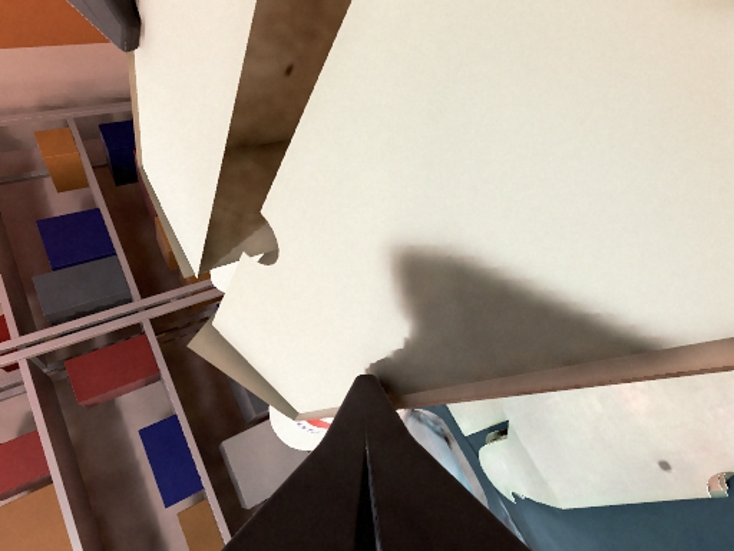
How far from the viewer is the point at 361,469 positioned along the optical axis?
0.219 ft

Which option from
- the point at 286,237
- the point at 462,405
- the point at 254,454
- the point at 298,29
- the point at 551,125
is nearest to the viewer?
the point at 551,125

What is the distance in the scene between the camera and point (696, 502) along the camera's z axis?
19.1cm

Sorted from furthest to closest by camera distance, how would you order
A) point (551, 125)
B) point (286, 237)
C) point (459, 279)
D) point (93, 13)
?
point (93, 13) > point (286, 237) > point (459, 279) > point (551, 125)

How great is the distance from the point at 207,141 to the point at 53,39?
1.87 metres

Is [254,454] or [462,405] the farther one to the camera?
[254,454]

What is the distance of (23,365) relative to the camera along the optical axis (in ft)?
5.43

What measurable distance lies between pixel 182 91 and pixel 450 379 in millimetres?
91

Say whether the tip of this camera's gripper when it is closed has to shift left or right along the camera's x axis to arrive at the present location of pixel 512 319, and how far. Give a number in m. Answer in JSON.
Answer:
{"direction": "right", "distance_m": 0.020}

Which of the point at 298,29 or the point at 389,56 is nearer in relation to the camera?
the point at 389,56

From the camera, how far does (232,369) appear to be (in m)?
0.18

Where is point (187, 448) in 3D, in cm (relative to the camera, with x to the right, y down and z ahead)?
(-67.6, 64.9, 173.8)

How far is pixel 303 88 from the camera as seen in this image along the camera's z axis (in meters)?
0.19

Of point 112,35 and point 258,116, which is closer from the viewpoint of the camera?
point 112,35

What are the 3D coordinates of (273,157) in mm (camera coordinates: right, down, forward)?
(-44, -56, 219)

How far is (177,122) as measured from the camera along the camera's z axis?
12.6cm

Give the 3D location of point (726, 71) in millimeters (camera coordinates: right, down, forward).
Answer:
(25, -14, 32)

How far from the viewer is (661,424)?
17.9 centimetres

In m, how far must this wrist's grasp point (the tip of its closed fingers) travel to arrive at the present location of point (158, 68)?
0.10

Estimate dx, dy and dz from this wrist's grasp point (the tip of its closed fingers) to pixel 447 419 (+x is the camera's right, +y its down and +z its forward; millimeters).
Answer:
(59, 75, 221)

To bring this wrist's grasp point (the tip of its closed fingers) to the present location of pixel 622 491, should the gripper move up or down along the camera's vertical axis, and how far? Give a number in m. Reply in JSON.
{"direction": "down", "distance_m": 0.066}

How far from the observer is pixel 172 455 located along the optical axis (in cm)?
171.3

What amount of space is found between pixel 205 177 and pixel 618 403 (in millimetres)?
182

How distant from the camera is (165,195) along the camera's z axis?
0.18 m

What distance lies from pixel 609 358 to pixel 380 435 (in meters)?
0.04

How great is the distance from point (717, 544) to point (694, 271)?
214 mm
